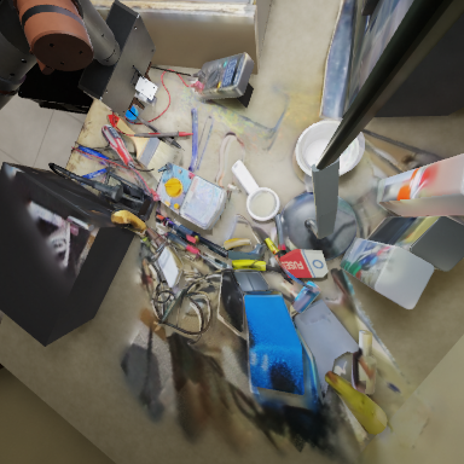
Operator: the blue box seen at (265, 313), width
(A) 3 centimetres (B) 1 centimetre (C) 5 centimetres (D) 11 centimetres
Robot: D
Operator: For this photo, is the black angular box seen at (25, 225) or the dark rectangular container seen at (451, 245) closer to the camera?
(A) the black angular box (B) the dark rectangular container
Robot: B
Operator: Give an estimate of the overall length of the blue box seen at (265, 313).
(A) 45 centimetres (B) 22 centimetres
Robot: B
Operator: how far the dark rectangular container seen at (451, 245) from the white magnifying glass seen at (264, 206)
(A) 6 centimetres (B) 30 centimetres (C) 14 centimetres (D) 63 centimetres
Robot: B
